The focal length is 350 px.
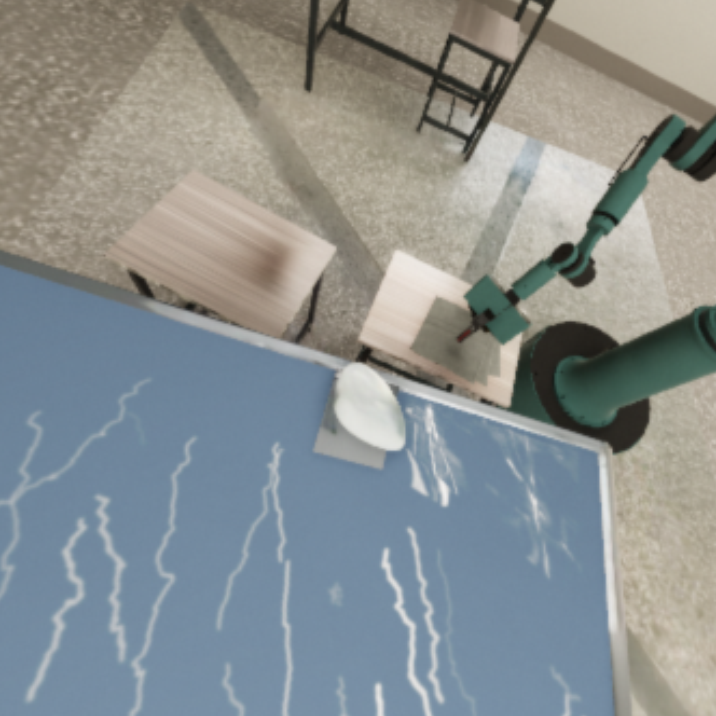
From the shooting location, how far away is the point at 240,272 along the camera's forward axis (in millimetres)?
841

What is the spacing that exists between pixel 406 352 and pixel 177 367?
0.539 metres

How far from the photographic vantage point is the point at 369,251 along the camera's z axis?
4.985 ft

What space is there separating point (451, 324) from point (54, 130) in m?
1.645

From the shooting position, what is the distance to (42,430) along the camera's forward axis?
35.8 centimetres

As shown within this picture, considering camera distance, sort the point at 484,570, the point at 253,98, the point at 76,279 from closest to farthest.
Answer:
the point at 484,570
the point at 76,279
the point at 253,98

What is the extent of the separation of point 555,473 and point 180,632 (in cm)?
45.5

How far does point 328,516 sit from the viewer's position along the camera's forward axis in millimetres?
374

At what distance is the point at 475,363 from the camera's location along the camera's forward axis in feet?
2.810

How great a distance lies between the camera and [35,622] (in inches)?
11.75

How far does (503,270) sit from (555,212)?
623 millimetres

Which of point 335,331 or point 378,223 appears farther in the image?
point 378,223

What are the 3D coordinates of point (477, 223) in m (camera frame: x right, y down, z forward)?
(0.612, -0.655, 1.741)

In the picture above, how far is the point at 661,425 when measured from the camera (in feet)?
4.771

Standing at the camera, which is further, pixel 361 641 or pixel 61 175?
pixel 61 175

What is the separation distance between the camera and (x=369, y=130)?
1.845 m

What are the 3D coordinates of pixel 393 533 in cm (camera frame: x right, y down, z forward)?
(4.3, 19.8, 37.8)
